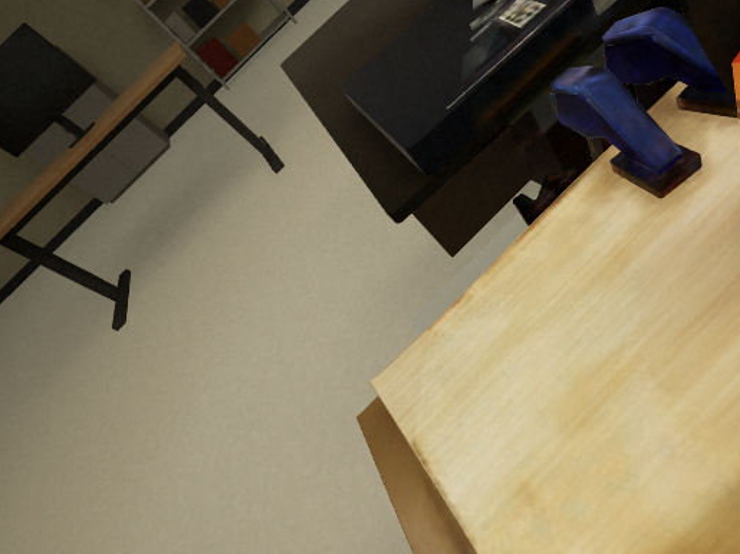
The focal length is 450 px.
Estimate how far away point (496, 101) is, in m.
0.466
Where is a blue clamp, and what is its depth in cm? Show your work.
Position in the image: (615, 118)
Edge pixels: (559, 77), (677, 186)
Apparent size = sqrt((677 - 559)**2 + (186 - 77)**2) = 161 px
True size ~ 7.7 cm
Depth = focal length * true size / apparent size = 450 * 7.7 / 161 = 21.5 cm
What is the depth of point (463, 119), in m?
0.462
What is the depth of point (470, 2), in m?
0.584
